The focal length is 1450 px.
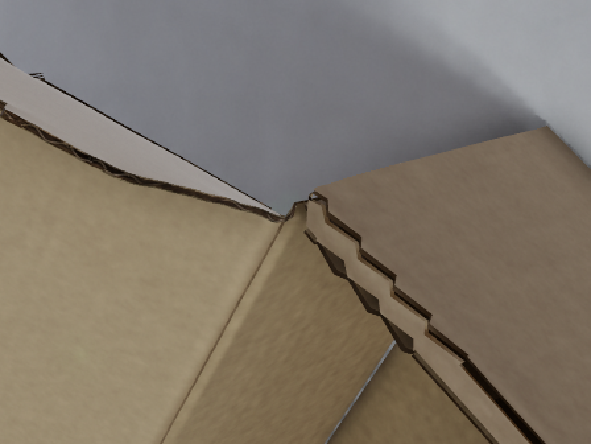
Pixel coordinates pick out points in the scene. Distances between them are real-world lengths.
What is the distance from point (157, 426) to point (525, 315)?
0.238 ft

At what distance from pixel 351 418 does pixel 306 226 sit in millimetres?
90

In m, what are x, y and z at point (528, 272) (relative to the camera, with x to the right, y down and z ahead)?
(0.035, 0.008, 0.219)

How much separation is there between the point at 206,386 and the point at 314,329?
0.024 m

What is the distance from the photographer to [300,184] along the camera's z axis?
301 mm

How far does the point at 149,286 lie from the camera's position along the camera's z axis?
0.767 feet

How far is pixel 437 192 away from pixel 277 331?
40mm

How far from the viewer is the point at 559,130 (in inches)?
10.00

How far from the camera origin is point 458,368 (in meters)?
0.199

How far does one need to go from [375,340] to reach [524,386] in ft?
0.269

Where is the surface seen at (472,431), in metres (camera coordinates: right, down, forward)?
(0.034, 0.040, 0.280)

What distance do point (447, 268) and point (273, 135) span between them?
99 mm

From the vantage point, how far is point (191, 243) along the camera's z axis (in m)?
0.227

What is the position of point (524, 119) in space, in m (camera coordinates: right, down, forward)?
(0.041, -0.018, 0.259)

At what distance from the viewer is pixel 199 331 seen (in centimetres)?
23.6

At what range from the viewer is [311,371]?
0.886 ft

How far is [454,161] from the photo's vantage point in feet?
0.763

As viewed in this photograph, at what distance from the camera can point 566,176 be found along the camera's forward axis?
24.5 cm
